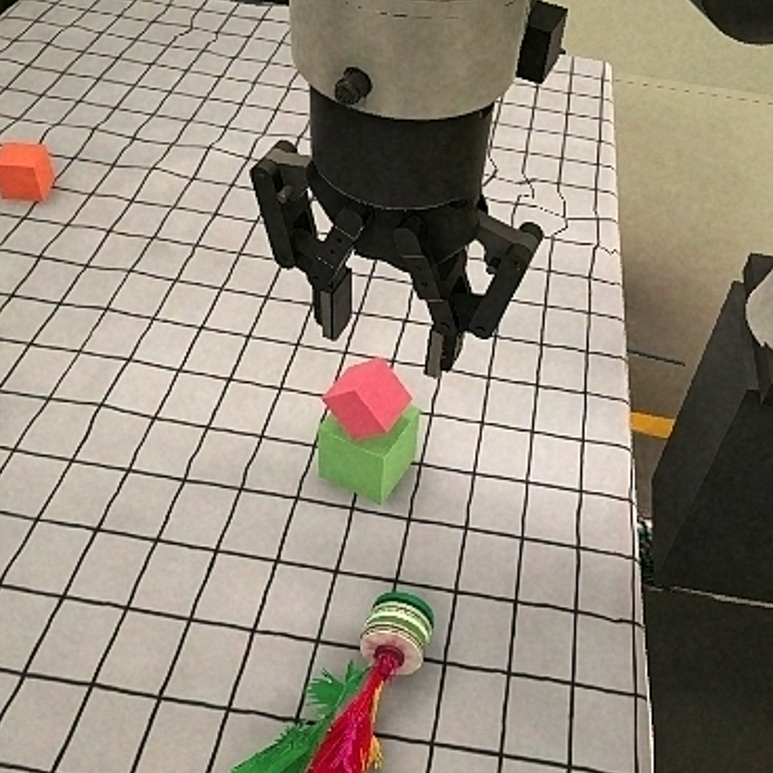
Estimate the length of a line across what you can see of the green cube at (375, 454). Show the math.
Physical size ≈ 6.7 cm
Opposite edges: (318, 454), (414, 454)
Size in pixels = 414 - 318 = 96 px
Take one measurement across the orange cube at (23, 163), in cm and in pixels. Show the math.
Physical size ≈ 5.1 cm
Opposite edges: (23, 142), (23, 201)
Size in pixels = 201 - 142 = 59 px
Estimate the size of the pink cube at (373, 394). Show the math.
Physical size ≈ 4.6 cm
Opposite edges: (339, 421), (397, 377)
Size in pixels = sqrt((397 - 339)^2 + (421 - 377)^2) = 73 px
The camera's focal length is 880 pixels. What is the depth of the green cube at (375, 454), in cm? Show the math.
Distance from the camera = focal length * physical size / size in pixels = 880 * 6.7 / 96 = 61.4 cm
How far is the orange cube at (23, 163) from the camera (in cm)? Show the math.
Distance from the camera = focal length * physical size / size in pixels = 880 * 5.1 / 59 = 76.1 cm
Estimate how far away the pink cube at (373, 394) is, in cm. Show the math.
Distance from the camera = focal length * physical size / size in pixels = 880 * 4.6 / 73 = 55.5 cm
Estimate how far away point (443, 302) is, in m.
0.42
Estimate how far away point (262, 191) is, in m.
0.41
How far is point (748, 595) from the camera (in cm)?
92.5
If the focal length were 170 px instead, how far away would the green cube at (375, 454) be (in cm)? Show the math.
Distance from the camera = focal length * physical size / size in pixels = 170 * 6.7 / 96 = 11.9 cm
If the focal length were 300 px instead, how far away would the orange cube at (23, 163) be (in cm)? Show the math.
Distance from the camera = focal length * physical size / size in pixels = 300 * 5.1 / 59 = 25.9 cm
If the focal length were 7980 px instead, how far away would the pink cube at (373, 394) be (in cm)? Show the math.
Distance from the camera = focal length * physical size / size in pixels = 7980 * 4.6 / 73 = 502.8 cm
